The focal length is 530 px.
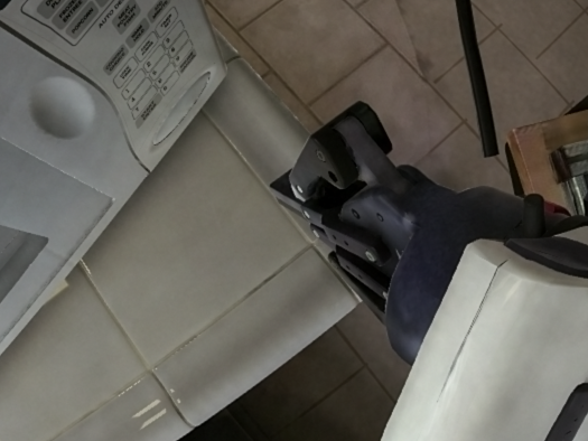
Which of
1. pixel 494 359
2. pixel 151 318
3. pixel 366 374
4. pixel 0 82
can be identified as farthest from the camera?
pixel 366 374

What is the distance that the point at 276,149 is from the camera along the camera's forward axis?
15.48 inches

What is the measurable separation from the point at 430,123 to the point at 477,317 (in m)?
1.333

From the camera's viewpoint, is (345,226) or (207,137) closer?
(345,226)

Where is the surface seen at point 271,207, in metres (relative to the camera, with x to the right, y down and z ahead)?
(-0.017, -0.010, 0.389)

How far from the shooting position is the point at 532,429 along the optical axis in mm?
93

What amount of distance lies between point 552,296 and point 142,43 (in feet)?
0.785

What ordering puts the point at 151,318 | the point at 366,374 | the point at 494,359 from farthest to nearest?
the point at 366,374
the point at 151,318
the point at 494,359

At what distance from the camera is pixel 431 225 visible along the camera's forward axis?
0.170 m

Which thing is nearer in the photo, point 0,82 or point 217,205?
point 0,82

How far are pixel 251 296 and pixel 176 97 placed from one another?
0.495 ft

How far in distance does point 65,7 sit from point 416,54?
4.342ft

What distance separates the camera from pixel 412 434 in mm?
96

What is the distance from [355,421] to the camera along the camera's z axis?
1239mm

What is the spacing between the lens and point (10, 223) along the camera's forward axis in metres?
0.257

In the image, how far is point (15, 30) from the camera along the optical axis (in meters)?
0.175

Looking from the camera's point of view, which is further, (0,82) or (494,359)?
(0,82)

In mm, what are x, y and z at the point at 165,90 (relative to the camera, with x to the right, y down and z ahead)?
(-80, -81, 313)

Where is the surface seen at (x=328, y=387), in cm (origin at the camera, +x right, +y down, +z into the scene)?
(9.0, 41.3, 125.5)

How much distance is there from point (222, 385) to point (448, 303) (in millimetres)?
299

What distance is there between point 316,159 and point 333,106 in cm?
120.3

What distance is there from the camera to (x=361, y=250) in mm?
212

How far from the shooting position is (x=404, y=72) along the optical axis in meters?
1.376
